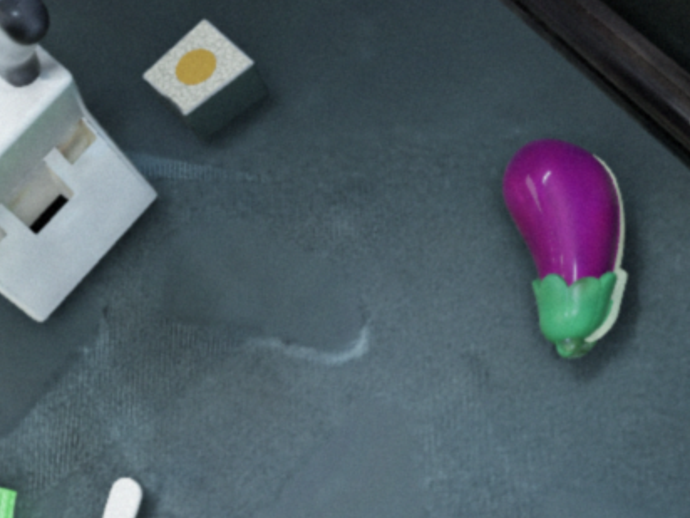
| the toy eggplant located at (545, 190) measured width | 3.5 centimeters |
| 3D distance between the toy eggplant located at (545, 190) and the knife block located at (30, 222) | 22.2 centimeters |
| the toy eggplant located at (545, 190) long side | 7.4 centimeters |
